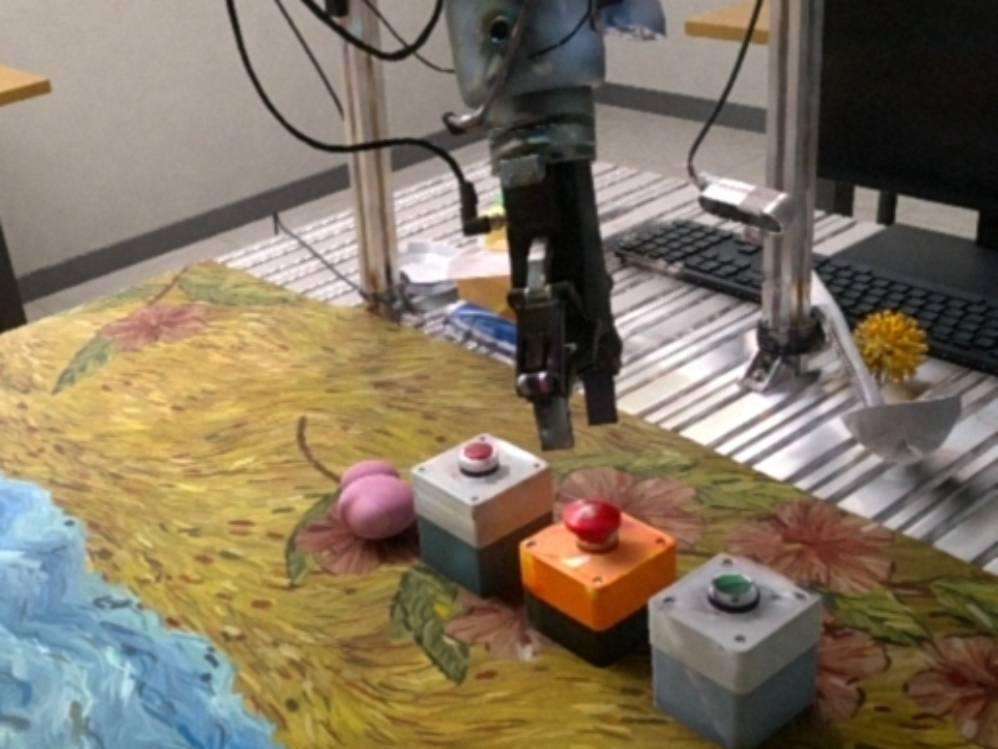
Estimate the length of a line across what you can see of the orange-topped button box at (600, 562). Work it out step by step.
Real size ~ 9.8 cm
Edge pixels: (556, 642), (628, 515)
Size in the image = sqrt((628 - 556)**2 + (642 - 515)**2) = 146 px
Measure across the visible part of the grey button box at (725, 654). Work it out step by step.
Real size ~ 9.5 cm
Edge pixels: (653, 654), (815, 654)
Size in the image = 815 - 653 = 162 px
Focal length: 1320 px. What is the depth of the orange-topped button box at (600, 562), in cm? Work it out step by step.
Distance from the camera = focal length * real size / size in the image = 1320 * 9.8 / 146 = 88.6 cm
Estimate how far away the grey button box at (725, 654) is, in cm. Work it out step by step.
Distance from the camera = focal length * real size / size in the image = 1320 * 9.5 / 162 = 77.4 cm
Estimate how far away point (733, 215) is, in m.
1.080
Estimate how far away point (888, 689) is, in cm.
80.9
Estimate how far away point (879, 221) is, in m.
2.021
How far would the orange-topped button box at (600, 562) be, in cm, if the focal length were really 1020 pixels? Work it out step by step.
Distance from the camera = focal length * real size / size in the image = 1020 * 9.8 / 146 = 68.5 cm
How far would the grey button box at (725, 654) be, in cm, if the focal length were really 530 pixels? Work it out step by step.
Distance from the camera = focal length * real size / size in the image = 530 * 9.5 / 162 = 31.1 cm
